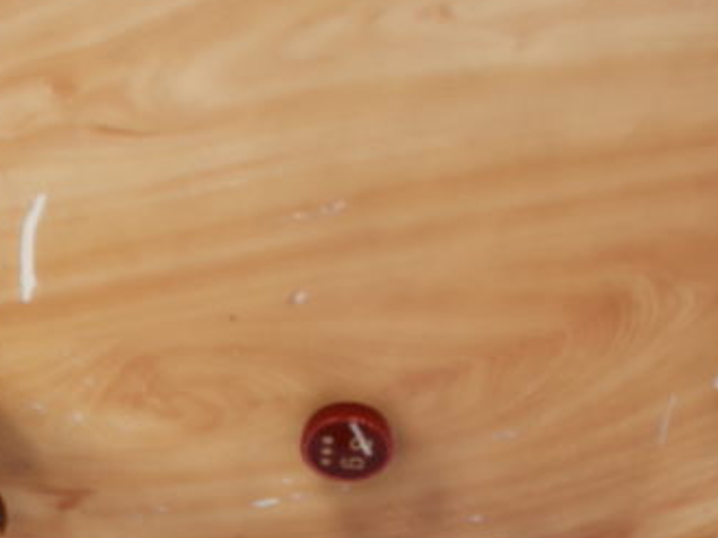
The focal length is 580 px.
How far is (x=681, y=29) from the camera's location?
0.367ft

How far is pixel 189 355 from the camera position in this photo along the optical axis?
0.150 metres

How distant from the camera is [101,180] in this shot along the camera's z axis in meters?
0.128

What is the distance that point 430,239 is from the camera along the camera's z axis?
13.6 centimetres

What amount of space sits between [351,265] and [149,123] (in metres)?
0.058

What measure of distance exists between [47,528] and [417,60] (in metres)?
0.213

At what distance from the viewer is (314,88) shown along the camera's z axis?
119mm

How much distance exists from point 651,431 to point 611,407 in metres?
0.022

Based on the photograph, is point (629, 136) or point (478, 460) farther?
point (478, 460)

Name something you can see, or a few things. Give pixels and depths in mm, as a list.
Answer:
- small dark red disc (344, 440): 152 mm

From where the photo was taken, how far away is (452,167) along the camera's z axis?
0.128m

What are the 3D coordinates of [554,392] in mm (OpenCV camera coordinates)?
(56, 36, 157)

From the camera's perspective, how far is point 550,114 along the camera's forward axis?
0.400ft

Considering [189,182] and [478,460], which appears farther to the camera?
[478,460]

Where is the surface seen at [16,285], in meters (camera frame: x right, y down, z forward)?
(-0.095, 0.005, 0.140)

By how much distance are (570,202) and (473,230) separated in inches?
0.97

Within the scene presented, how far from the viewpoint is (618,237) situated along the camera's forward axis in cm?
13.6

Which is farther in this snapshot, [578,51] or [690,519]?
[690,519]
